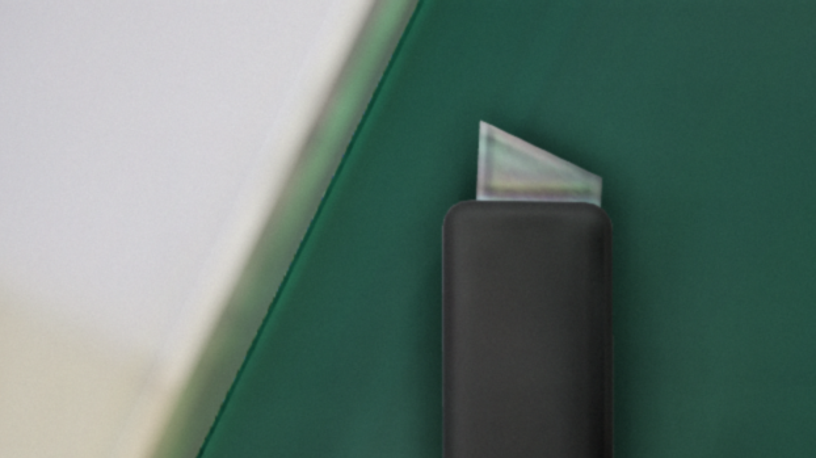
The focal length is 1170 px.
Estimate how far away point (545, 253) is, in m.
0.155
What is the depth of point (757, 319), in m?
0.169
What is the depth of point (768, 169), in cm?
17.0
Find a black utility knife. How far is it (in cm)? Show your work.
Pixel: (549, 316)
Edge pixels: (443, 438), (613, 438)
Apparent span = 613 − 443 = 170 px
Actual span ≈ 2.3 cm
Depth = focal length × actual span ÷ apparent span = 1170 × 2.3 ÷ 170 = 15.8 cm
